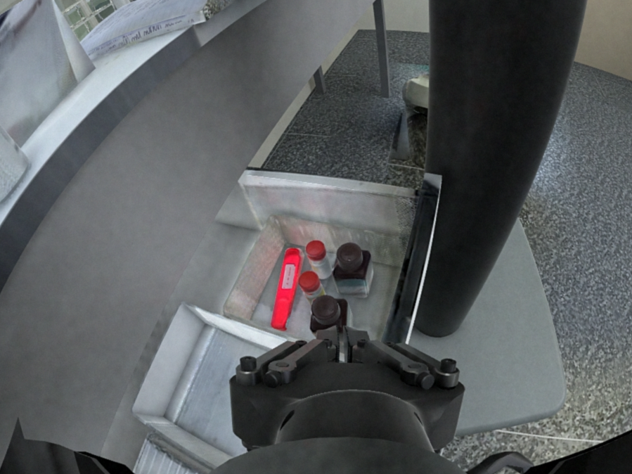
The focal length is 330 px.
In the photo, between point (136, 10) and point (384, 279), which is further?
point (384, 279)

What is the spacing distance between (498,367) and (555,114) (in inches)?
22.27

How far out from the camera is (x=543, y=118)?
0.693 ft

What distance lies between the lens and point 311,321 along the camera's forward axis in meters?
0.333

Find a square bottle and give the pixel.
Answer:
(353,283)

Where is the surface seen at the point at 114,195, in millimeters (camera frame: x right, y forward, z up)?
(-152, 217, 33)

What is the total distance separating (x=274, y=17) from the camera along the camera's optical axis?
34.7 cm

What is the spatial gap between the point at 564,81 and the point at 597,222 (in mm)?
1205

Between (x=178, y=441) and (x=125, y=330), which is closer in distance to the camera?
(x=125, y=330)

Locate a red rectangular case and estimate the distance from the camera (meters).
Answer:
(285, 302), 0.393 meters

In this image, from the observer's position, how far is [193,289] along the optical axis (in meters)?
0.450

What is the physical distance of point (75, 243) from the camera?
0.191m

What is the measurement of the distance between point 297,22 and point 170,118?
26.4 cm

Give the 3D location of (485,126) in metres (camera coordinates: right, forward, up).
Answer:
(0.136, 0.233, 0.090)

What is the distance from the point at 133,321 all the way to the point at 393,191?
27.4 cm

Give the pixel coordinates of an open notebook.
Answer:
(176, 0)

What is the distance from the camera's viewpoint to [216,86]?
0.965 ft

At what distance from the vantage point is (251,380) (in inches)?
4.42

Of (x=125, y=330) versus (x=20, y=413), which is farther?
(x=125, y=330)

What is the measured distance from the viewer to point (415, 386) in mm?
115
